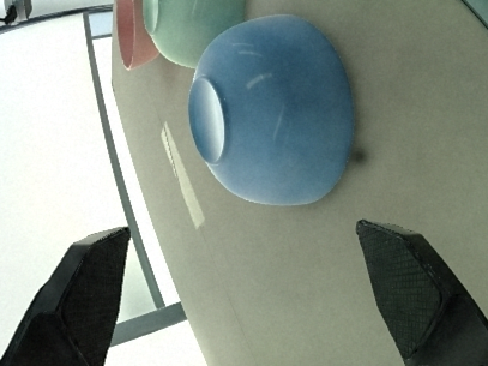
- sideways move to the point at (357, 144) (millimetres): right 63
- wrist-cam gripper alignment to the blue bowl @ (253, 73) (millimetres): right 7, then up 42
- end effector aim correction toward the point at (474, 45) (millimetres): right 87, then up 70
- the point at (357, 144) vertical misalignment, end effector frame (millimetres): up 8
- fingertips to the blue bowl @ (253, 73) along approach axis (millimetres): 70
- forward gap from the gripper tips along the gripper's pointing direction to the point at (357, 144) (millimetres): 61
